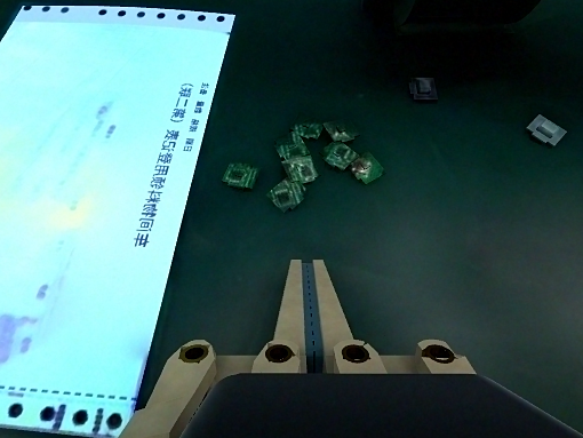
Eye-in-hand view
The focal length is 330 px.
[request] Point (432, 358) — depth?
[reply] 2.7 in
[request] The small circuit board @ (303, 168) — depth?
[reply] 6.5 in
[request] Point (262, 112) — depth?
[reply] 7.3 in
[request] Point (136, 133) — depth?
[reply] 7.0 in
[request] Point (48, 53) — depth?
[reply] 8.0 in
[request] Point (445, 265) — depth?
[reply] 5.7 in
